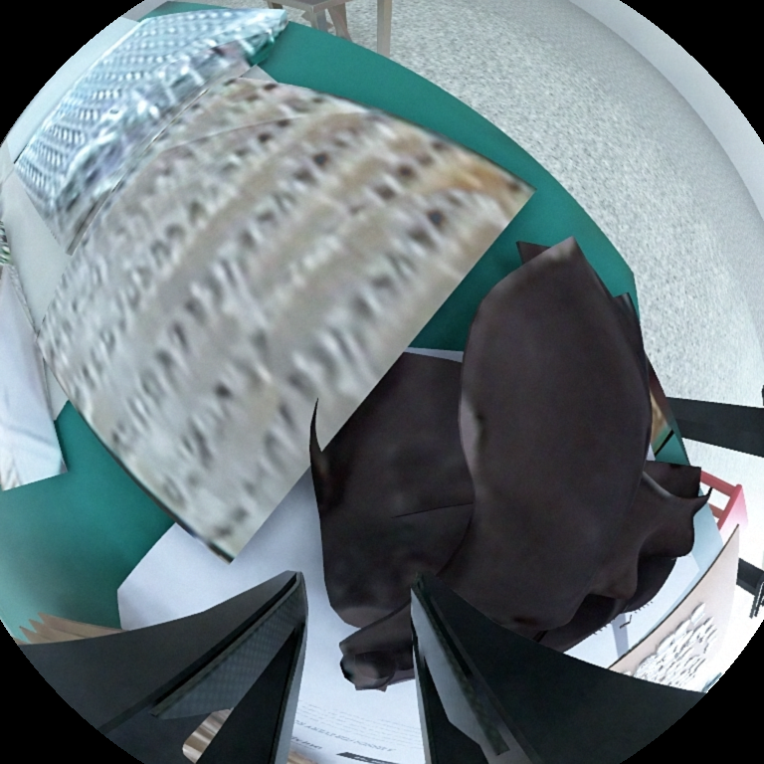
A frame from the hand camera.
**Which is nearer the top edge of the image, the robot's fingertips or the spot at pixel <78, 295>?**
The spot at pixel <78, 295> is nearer the top of the image than the robot's fingertips.

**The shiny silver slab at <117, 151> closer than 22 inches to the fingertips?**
Yes.

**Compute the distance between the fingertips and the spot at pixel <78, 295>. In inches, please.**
I estimate 7 inches.

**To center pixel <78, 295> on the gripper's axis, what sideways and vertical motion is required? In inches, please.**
The alignment correction needed for pixel <78, 295> in the tool frame is 6 inches to the left and 4 inches up.

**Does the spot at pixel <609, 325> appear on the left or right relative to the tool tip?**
Pretty sure it's right.

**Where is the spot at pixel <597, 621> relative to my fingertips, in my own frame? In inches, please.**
Looks like 5 inches to the right, 3 inches down and 1 inch forward.

